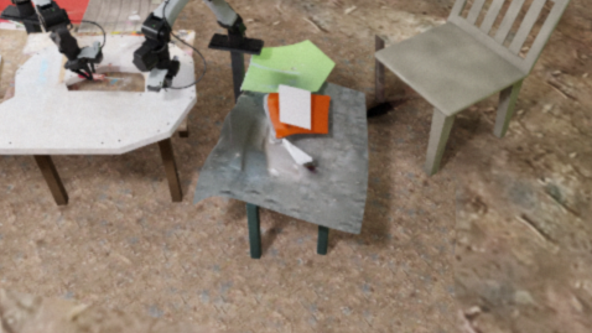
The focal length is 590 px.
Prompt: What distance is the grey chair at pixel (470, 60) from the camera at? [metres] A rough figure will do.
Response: Maybe 2.6 meters.

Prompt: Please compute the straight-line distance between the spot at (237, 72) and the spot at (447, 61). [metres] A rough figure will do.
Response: They're about 0.9 meters apart.

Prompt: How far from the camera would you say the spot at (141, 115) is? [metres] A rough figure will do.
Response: Maybe 2.1 meters.

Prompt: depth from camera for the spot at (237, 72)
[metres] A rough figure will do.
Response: Roughly 2.5 meters from the viewpoint.

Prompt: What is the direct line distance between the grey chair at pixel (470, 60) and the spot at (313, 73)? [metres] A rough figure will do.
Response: Roughly 0.7 meters in a straight line.

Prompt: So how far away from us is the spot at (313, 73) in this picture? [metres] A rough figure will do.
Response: I'd say 2.5 meters.

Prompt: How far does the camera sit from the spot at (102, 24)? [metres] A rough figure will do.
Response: The depth is 2.6 meters.

